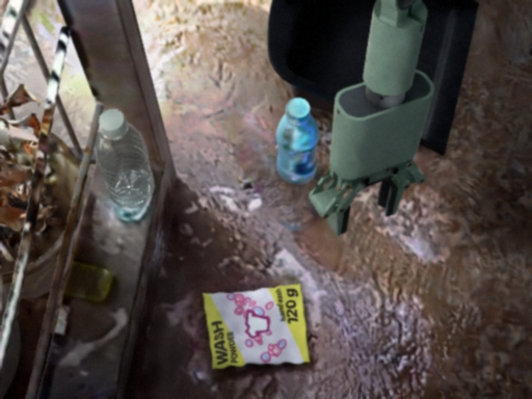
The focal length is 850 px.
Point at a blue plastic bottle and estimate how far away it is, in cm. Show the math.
Location: (290, 142)
Endpoints: (278, 149), (316, 149)
Size in the image = 316 - 278 = 38 px
Real size: about 5.2 cm
Depth = focal length * real size / size in the image = 850 * 5.2 / 38 = 116.3 cm
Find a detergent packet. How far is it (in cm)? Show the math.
Location: (274, 318)
Endpoints: (209, 332), (305, 323)
Size in the image = sqrt((305 - 209)^2 + (332 - 323)^2) = 96 px
Real size: about 12.7 cm
Depth = focal length * real size / size in the image = 850 * 12.7 / 96 = 112.4 cm
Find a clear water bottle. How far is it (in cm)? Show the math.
Location: (112, 161)
Endpoints: (100, 171), (148, 161)
Size in the image = sqrt((148 - 100)^2 + (171 - 161)^2) = 49 px
Real size: about 5.8 cm
Depth = focal length * real size / size in the image = 850 * 5.8 / 49 = 100.6 cm
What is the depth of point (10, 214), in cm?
89.6
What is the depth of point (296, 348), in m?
1.093
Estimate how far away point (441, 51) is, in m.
1.307
